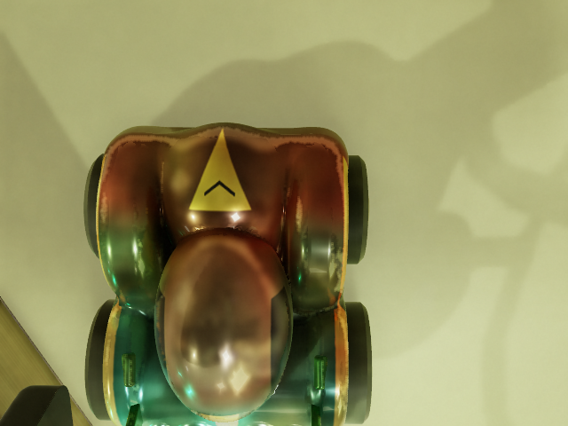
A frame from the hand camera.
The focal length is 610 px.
How far should the end effector advance along its axis to be level with the point at column 452, row 17?
(A) 5.0 cm
(B) 2.3 cm
A
Before grasping the point at column 201, row 280, what lateral and vertical alignment move is needed?
(A) 2.5 cm left and 1.7 cm up
(B) 2.5 cm right and 1.7 cm up
A
How far is the point at column 201, row 280 from me, looking through this camera?
(A) 56.2 cm
(B) 32.9 cm
(C) 19.3 cm
(D) 11.3 cm
D
Identify whether the point at column 483, row 36 is left or right of the gripper in the image.
(A) right
(B) left
A
Quick one: lateral offset from the jaws to the point at column 452, row 17?
(A) 2.9 cm right
(B) 2.9 cm left
A
Robot self-check: advance 8 cm in gripper direction; still short of the point at column 483, row 36?
(A) Yes
(B) No
B
